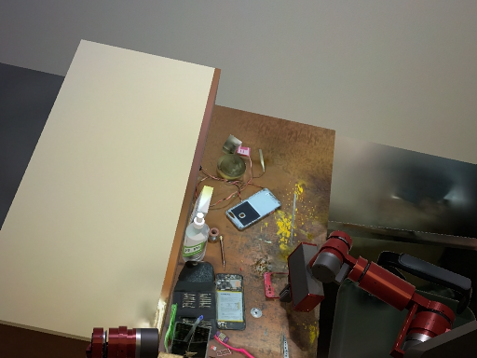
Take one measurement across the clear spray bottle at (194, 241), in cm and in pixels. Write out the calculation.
Physical span ≈ 5.7 cm
Edge pixels: (184, 240), (206, 244)
Span in the image = √((206 − 184)² + (244 − 240)²) = 22 px
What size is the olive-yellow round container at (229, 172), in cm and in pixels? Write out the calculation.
Physical span ≈ 8.1 cm
Edge pixels: (217, 166), (245, 166)
Span in the image = 245 − 217 = 28 px
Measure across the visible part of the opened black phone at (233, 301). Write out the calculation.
Physical span ≈ 7.2 cm
Edge pixels: (216, 302), (244, 301)
Span in the image = √((244 − 216)² + (302 − 301)²) = 28 px
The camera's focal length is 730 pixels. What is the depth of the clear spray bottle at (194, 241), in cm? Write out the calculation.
Distance from the camera = focal length × physical span ÷ span in the image = 730 × 5.7 ÷ 22 = 189.1 cm
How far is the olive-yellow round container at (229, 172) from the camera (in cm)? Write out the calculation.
Distance from the camera = focal length × physical span ÷ span in the image = 730 × 8.1 ÷ 28 = 211.2 cm
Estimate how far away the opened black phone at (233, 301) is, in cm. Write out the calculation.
Distance from the camera = focal length × physical span ÷ span in the image = 730 × 7.2 ÷ 28 = 187.7 cm
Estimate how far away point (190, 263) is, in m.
1.88
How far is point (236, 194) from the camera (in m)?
2.04
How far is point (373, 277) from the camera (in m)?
1.61
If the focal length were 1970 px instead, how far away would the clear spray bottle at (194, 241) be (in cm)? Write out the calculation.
Distance from the camera = focal length × physical span ÷ span in the image = 1970 × 5.7 ÷ 22 = 510.4 cm
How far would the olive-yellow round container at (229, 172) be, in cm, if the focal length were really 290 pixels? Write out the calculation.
Distance from the camera = focal length × physical span ÷ span in the image = 290 × 8.1 ÷ 28 = 83.9 cm
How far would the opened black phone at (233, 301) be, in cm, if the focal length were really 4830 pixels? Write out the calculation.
Distance from the camera = focal length × physical span ÷ span in the image = 4830 × 7.2 ÷ 28 = 1242.0 cm
